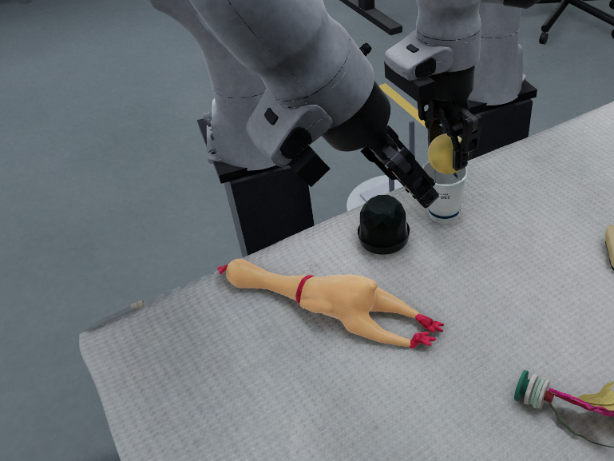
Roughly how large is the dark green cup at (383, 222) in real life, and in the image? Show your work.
True size ≈ 8.1 cm
Opposite edges: (383, 194), (383, 247)
Apparent size = 247 − 194 = 53 px
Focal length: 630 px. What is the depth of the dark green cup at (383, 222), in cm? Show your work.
Depth = focal length × true size / apparent size = 630 × 8.1 / 53 = 96.3 cm
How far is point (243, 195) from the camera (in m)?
1.154
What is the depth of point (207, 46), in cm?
100.6
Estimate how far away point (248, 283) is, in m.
0.916
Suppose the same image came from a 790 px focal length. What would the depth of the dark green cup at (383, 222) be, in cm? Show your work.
Depth = focal length × true size / apparent size = 790 × 8.1 / 53 = 120.7 cm
